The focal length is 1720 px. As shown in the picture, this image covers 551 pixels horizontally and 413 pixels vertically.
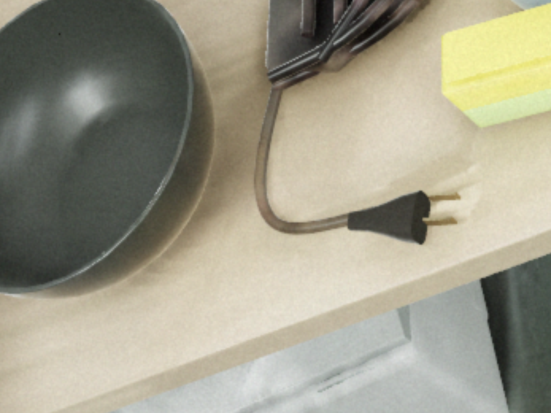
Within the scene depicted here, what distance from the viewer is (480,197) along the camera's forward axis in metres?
0.801

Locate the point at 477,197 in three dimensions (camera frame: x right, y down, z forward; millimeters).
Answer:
(95, -4, 802)

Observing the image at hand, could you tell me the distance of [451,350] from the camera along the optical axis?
4.890 feet

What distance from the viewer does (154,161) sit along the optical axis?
91.7 centimetres

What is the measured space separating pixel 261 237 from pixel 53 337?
132 mm

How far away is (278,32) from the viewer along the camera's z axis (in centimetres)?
89.1

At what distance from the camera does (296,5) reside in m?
0.892

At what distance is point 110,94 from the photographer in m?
0.948

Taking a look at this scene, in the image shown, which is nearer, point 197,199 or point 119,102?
point 197,199

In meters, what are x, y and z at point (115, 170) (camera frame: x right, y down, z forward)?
(-0.086, -0.019, 0.930)

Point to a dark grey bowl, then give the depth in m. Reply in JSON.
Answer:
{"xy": [67, 196], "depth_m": 0.942}

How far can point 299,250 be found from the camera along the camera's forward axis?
84.7 cm

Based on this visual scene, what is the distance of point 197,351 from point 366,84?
0.158m

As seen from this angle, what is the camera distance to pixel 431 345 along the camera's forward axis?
1451 mm

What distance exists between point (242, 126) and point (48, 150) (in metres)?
0.121

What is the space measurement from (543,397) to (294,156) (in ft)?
2.453

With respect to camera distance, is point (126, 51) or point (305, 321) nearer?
point (305, 321)
